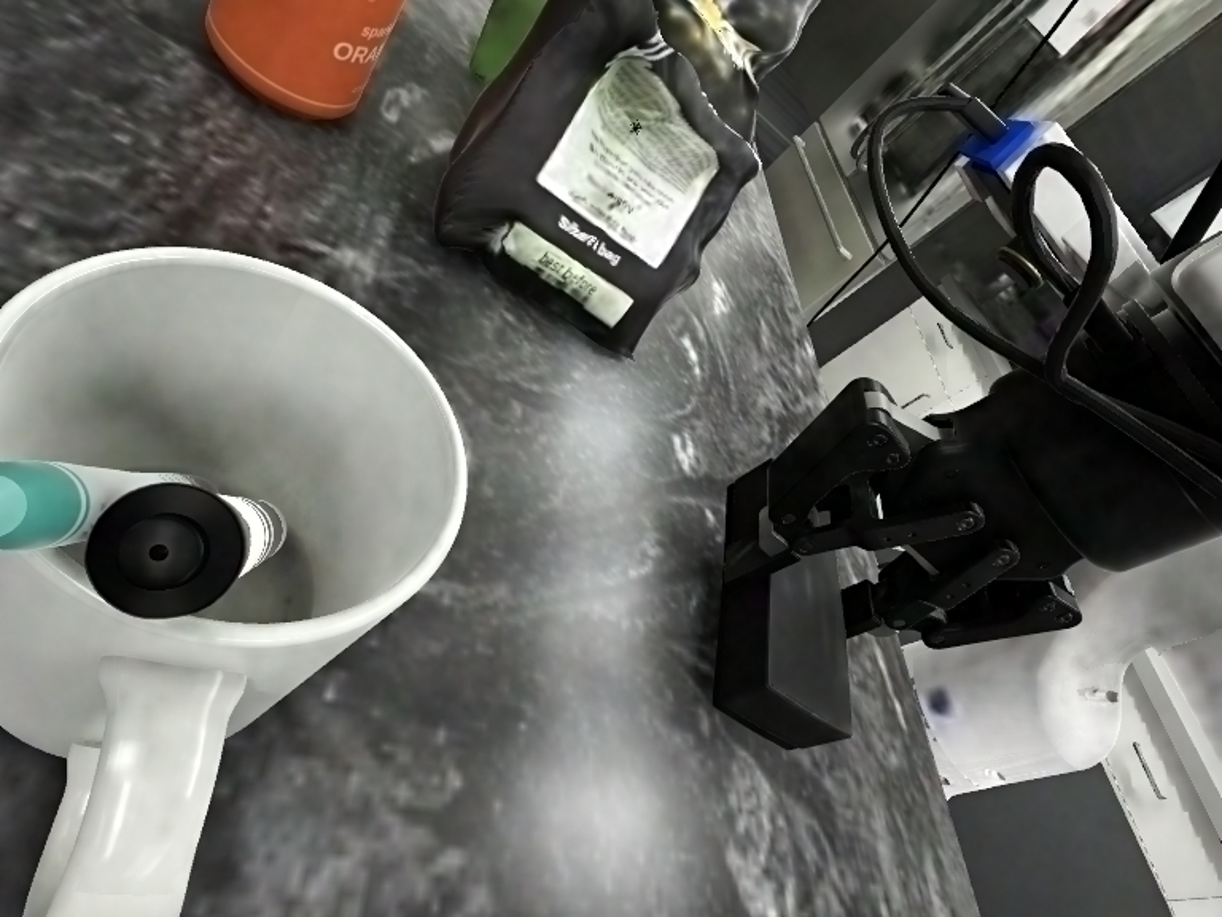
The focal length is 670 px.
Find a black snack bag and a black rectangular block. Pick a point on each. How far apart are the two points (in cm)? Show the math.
Black snack bag: at (624, 137), depth ≈ 32.7 cm
Black rectangular block: at (759, 672), depth ≈ 25.2 cm
Gap in the image plane ≈ 24.2 cm
Depth gap = 32.7 - 25.2 = 7.5 cm
Straight-line distance = √(gap in the image plane² + depth gap²) = √(24.2² + 7.5²) = 25.3 cm
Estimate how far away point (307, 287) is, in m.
0.143
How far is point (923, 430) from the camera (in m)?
0.231
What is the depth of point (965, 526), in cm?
23.5
